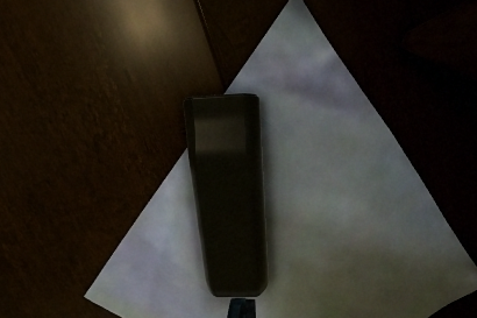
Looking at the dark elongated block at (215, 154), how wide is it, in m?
About 0.050 m, judging by the image.
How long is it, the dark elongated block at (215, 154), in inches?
Somewhere around 6.0 in.
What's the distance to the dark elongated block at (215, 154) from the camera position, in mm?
I'd estimate 136 mm.
